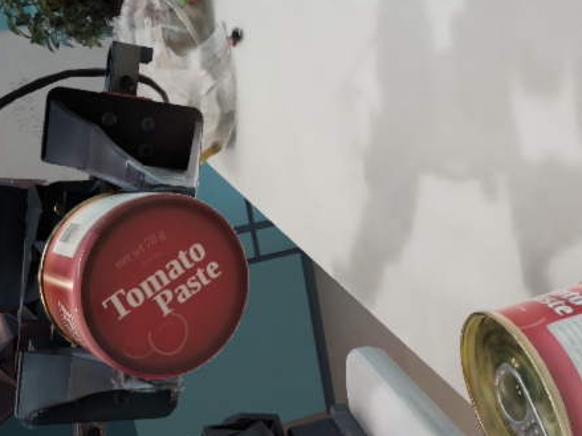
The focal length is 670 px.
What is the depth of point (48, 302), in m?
0.202
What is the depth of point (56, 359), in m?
0.237
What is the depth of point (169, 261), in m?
0.188
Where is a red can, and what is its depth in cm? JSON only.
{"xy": [157, 260], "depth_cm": 18.6}
